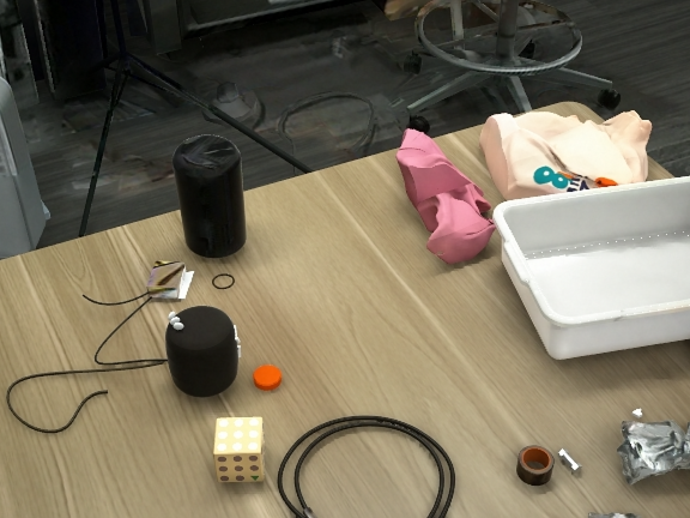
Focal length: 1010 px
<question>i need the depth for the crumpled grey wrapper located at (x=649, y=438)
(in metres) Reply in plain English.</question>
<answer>Roughly 1.23 m.</answer>
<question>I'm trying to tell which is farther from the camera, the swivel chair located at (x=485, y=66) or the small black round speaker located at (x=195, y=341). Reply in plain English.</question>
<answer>The swivel chair, it's more distant.</answer>
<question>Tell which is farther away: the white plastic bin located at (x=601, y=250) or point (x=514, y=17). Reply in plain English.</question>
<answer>My answer is point (x=514, y=17).</answer>
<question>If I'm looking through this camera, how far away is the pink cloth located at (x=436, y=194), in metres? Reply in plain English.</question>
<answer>Close to 1.61 m.</answer>
